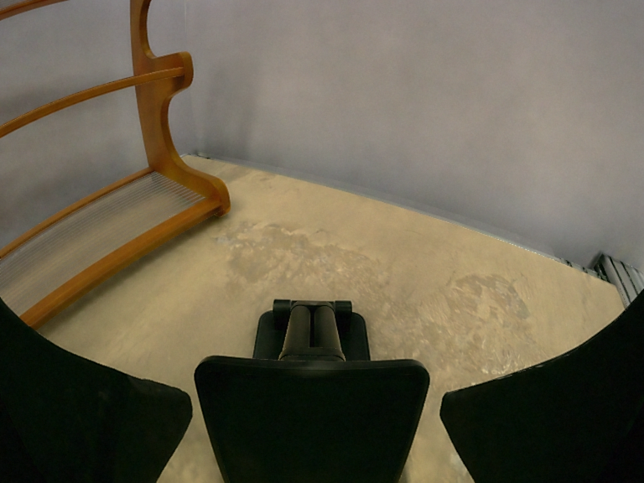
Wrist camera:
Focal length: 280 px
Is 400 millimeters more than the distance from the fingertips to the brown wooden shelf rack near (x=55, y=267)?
Yep.
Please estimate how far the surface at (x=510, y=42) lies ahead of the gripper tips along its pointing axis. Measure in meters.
The forward offset of the surface at (x=510, y=42) from the gripper's fingertips along the gripper's pointing direction is 0.159 meters.
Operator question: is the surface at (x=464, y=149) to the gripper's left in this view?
Nope.
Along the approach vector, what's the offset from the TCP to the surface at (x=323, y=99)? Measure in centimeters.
The axial distance from the jaws to the surface at (x=323, y=99) is 30.4 centimeters.
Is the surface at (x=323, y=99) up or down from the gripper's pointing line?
In the gripper frame, the vertical direction toward the surface at (x=323, y=99) is up.
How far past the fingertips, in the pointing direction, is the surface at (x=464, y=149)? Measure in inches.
Projected onto the approach axis, the distance from the fingertips to the surface at (x=464, y=149) comes to 9.6 inches.
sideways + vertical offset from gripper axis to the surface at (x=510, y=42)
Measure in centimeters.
The alignment correction needed for the surface at (x=510, y=42) in the gripper's own frame is 21.4 centimeters to the right and 25.7 centimeters up.
